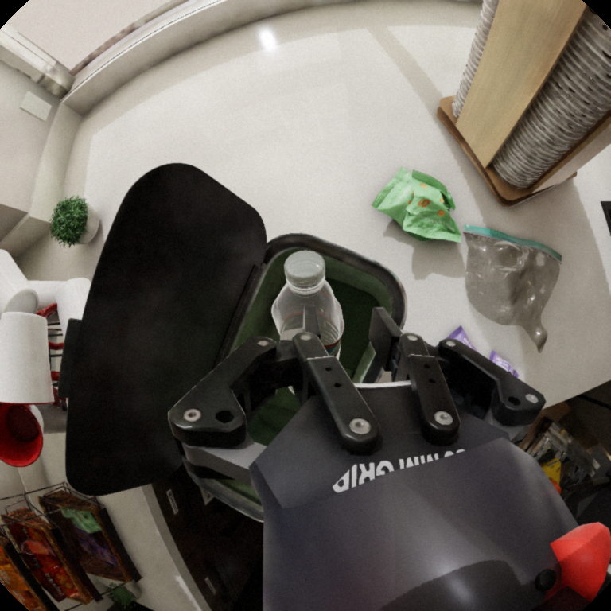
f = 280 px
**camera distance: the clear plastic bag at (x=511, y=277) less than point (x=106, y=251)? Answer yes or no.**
No

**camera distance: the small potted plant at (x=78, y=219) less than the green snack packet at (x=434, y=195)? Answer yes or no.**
No

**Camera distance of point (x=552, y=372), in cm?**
Looks like 33.3 cm.

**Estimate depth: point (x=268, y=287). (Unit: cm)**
Roughly 24.8 cm.

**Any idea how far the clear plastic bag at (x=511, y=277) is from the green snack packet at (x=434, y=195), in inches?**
About 6.1 in.

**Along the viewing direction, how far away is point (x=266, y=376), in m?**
That's 0.118 m.

